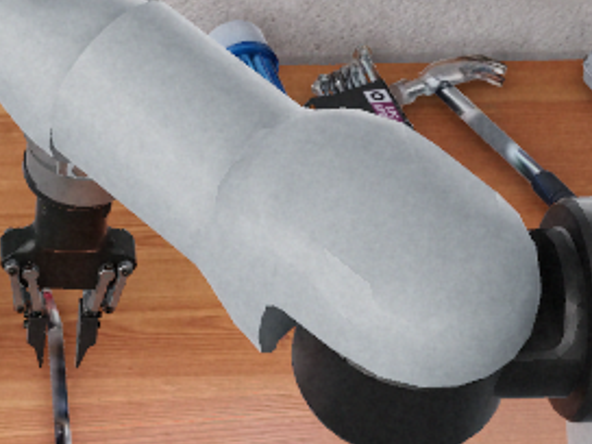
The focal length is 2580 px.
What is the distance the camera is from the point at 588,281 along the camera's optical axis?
114.5cm

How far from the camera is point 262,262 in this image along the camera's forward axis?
1.134 m

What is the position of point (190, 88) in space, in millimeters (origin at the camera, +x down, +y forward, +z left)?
(-61, 1177, 48)

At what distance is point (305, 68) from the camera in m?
2.231

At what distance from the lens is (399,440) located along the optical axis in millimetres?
1164

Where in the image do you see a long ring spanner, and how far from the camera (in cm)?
(57, 384), 187.3 cm

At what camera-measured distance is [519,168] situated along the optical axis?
2133 mm

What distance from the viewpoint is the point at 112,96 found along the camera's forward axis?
3.878ft

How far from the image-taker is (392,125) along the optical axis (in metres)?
1.161

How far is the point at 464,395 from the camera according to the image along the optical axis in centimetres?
114.2
